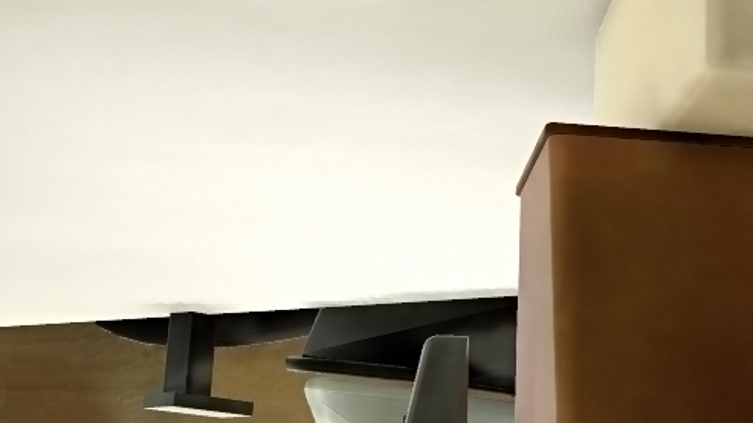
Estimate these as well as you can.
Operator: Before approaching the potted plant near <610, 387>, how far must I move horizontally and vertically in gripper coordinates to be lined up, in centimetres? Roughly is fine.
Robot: Move the gripper 2 centimetres to the left and 2 centimetres down.
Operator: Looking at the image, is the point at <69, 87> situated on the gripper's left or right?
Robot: Looks like left.
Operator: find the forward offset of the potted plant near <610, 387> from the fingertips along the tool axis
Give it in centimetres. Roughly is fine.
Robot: Around 3 centimetres to go.
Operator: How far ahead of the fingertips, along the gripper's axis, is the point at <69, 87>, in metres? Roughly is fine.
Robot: About 0.24 metres along the axis.
